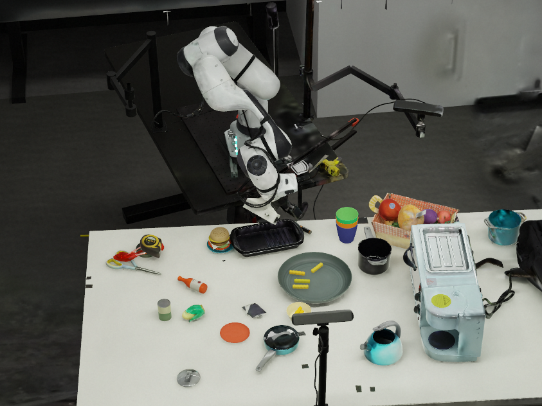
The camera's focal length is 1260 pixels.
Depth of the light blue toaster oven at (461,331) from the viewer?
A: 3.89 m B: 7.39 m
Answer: A
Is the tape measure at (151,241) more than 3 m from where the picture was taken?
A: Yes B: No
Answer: A
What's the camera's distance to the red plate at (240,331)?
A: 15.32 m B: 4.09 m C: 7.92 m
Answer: B
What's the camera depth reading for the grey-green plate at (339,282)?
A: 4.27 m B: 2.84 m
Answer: A
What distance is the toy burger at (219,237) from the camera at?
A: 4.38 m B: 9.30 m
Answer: A
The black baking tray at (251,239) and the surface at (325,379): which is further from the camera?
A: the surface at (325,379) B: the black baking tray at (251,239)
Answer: B
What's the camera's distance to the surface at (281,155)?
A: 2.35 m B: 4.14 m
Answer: B
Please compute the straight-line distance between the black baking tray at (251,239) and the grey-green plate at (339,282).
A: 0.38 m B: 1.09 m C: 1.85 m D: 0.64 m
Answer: A
